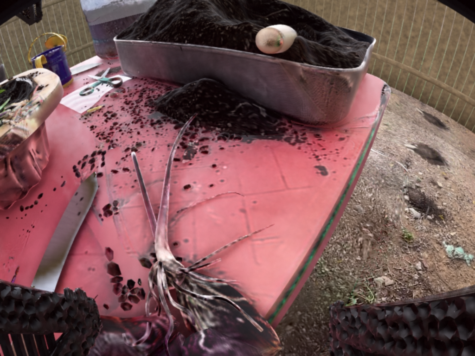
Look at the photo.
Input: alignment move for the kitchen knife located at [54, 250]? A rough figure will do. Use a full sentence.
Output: The move is 6 inches to the left and 0 inches up.
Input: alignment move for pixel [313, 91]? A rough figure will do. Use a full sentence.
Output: The move is 4 inches to the right and 7 inches up.
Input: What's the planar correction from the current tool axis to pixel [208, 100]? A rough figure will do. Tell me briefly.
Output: You'd move 1 inch to the left and 7 inches up.
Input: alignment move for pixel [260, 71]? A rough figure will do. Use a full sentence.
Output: The move is 2 inches to the right and 8 inches up.
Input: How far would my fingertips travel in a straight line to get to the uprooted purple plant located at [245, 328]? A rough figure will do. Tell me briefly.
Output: About 3 inches from the uprooted purple plant located at [245, 328].
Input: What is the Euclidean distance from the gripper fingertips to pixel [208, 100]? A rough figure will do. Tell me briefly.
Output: About 11 inches from pixel [208, 100].
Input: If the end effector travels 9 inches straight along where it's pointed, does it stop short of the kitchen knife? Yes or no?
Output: no
